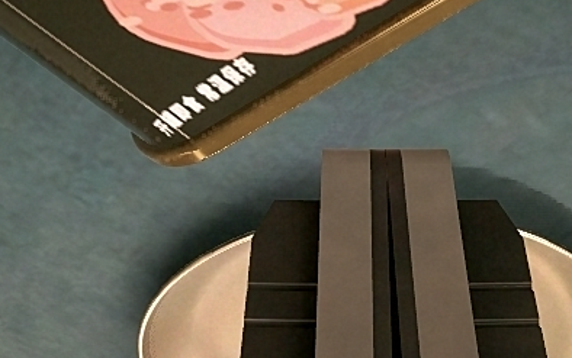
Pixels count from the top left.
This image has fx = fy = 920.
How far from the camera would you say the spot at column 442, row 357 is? 8.0 centimeters
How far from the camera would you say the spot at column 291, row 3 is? 12.3 centimeters
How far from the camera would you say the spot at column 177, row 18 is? 12.6 centimeters
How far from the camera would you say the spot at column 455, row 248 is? 8.7 centimeters
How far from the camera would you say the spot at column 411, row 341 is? 8.1 centimeters
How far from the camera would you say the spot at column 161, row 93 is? 13.7 centimeters
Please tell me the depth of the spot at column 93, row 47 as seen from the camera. 13.0 centimeters
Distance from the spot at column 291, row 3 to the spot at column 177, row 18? 1.6 centimeters
